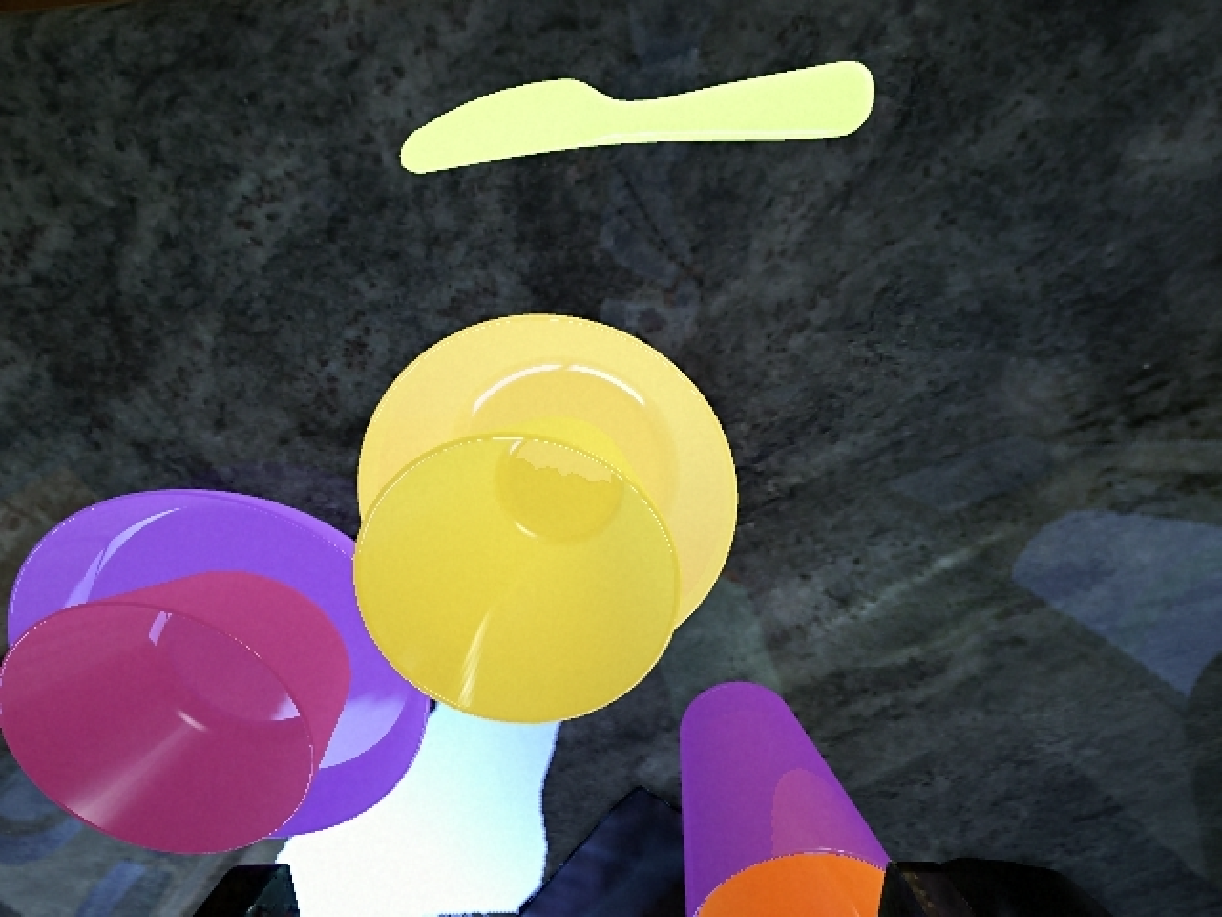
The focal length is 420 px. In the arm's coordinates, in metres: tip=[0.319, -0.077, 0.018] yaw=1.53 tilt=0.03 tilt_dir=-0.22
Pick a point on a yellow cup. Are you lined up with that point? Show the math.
Yellow cup: pixel (459, 547)
Spot straight below the gripper: (601, 602)
Error right in the image ≈ -0.048 m
Error up in the image ≈ 0.016 m
Image right, in the arm's axes = (cos(yaw), sin(yaw)) = (cos(1.53), sin(1.53)) = (0.041, 0.999)
Image up, in the arm's axes = (-sin(yaw), cos(yaw)) = (-0.999, 0.041)
Move = error right × image right + error up × image up = -0.048 × (0.041, 0.999) + 0.016 × (-0.999, 0.041) = (-0.018, -0.047) m
New position = tip + move = (0.319, -0.077) + (-0.018, -0.047) = (0.301, -0.124) m
Length of the move = √((-0.018)² + (-0.047)²) = 0.050 m
Lined up (within 0.02 m)? 0.050 ≥ 0.02, so no
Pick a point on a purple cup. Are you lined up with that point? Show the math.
Purple cup: pixel (734, 810)
Spot straight below the gripper: (601, 602)
Error right in the image ≈ 0.047 m
Error up in the image ≈ -0.077 m
Image right, in the arm's axes = (cos(yaw), sin(yaw)) = (cos(1.53), sin(1.53)) = (0.041, 0.999)
Image up, in the arm's axes = (-sin(yaw), cos(yaw)) = (-0.999, 0.041)
Move = error right × image right + error up × image up = 0.047 × (0.041, 0.999) + (-0.077) × (-0.999, 0.041) = (0.079, 0.044) m
New position = tip + move = (0.319, -0.077) + (0.079, 0.044) = (0.398, -0.033) m
Length of the move = √(0.079² + 0.044²) = 0.090 m
Lined up (within 0.02 m)? 0.090 ≥ 0.02, so no
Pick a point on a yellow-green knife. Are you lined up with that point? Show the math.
Yellow-green knife: pixel (816, 107)
Spot straight below the gripper: (601, 602)
Error right in the image ≈ 0.076 m
Error up in the image ≈ 0.164 m
Image right, in the arm's axes = (cos(yaw), sin(yaw)) = (cos(1.53), sin(1.53)) = (0.041, 0.999)
Image up, in the arm's axes = (-sin(yaw), cos(yaw)) = (-0.999, 0.041)
Move = error right × image right + error up × image up = 0.076 × (0.041, 0.999) + 0.164 × (-0.999, 0.041) = (-0.161, 0.083) m
New position = tip + move = (0.319, -0.077) + (-0.161, 0.083) = (0.158, 0.006) m
Length of the move = √((-0.161)² + 0.083²) = 0.181 m
Lined up (within 0.02 m)? 0.181 ≥ 0.02, so no
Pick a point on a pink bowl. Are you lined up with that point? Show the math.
Pink bowl: pixel (109, 711)
Spot straight below the gripper: (601, 602)
Error right in the image ≈ -0.223 m
Error up in the image ≈ -0.076 m
Image right, in the arm's axes = (cos(yaw), sin(yaw)) = (cos(1.53), sin(1.53)) = (0.041, 0.999)
Image up, in the arm's axes = (-sin(yaw), cos(yaw)) = (-0.999, 0.041)
Move = error right × image right + error up × image up = -0.223 × (0.041, 0.999) + (-0.076) × (-0.999, 0.041) = (0.067, -0.226) m
New position = tip + move = (0.319, -0.077) + (0.067, -0.226) = (0.386, -0.303) m
Length of the move = √(0.067² + (-0.226)²) = 0.236 m
Lined up (within 0.02 m)? 0.236 ≥ 0.02, so no
